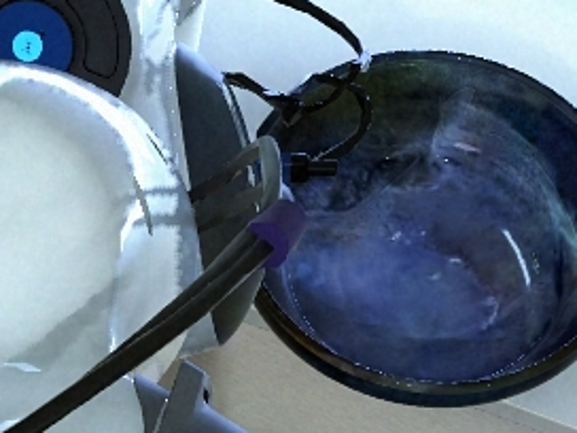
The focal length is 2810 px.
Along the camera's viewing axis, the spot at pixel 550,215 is one hundred thirty-three centimetres out.
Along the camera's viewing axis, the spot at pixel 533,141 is one hundred thirty-three centimetres out.
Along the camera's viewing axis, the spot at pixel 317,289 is one hundred thirty-one centimetres out.
